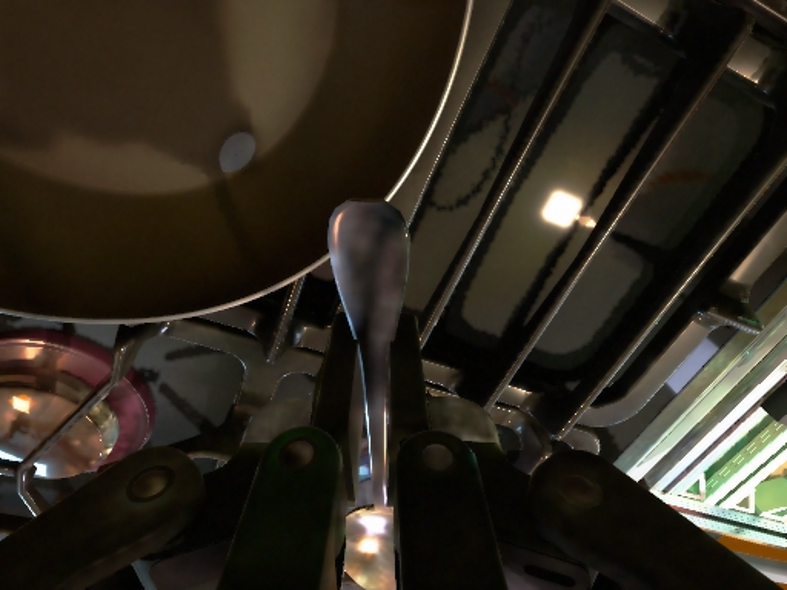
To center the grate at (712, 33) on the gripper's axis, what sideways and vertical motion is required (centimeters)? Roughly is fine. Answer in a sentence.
It's 12 cm right and 7 cm up.
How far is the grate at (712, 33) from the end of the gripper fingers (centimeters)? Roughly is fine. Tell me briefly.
Around 17 cm to the grate at (712, 33).
